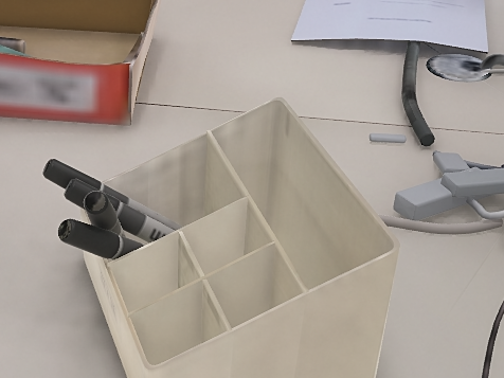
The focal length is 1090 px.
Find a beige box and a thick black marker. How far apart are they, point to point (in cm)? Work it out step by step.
Beige box: pixel (249, 198), depth ≈ 75.5 cm
Thick black marker: pixel (94, 203), depth ≈ 72.6 cm
Offset in the image plane ≈ 10.5 cm
Depth offset = 75.5 − 72.6 = 2.9 cm
Straight-line distance = √(offset in the image plane² + depth offset²) = √(10.5² + 2.9²) = 10.9 cm
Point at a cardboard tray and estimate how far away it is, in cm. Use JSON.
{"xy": [77, 54], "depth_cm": 118.7}
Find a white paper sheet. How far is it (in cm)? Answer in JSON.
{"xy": [444, 5], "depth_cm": 130.2}
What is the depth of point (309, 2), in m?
1.337
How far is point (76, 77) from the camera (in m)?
1.034
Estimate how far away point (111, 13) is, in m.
1.226
